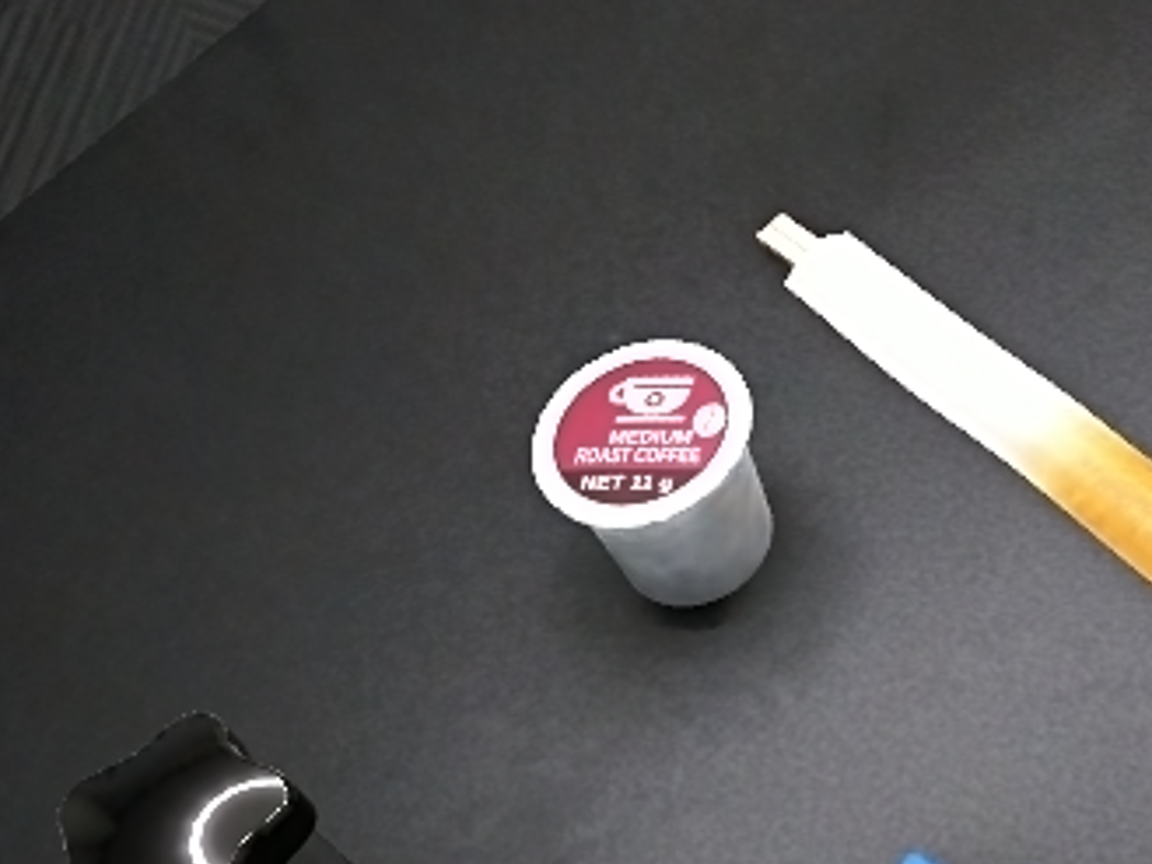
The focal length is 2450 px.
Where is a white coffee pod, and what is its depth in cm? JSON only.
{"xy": [691, 414], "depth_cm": 54.6}
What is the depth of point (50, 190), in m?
0.71
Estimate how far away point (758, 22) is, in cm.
68.9
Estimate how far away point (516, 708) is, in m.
0.56
